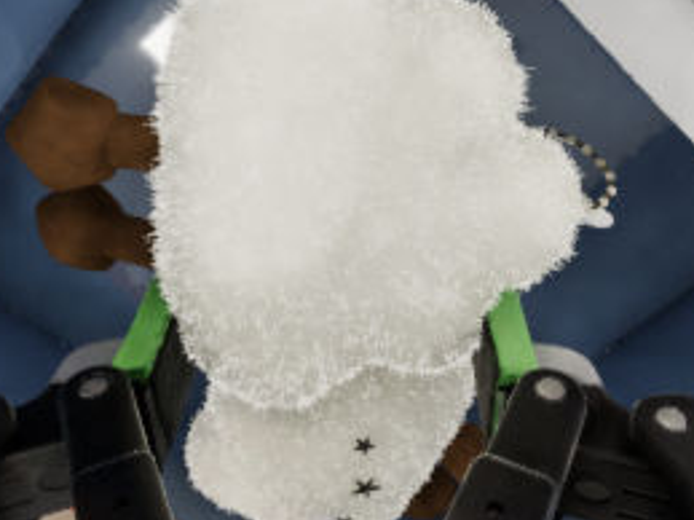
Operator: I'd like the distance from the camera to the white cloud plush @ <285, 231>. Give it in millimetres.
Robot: 120
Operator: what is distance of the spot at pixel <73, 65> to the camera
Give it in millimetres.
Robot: 181
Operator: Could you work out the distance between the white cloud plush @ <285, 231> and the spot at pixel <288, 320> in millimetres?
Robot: 20
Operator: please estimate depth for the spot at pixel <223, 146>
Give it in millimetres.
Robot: 114
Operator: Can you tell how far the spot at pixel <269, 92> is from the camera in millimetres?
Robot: 108
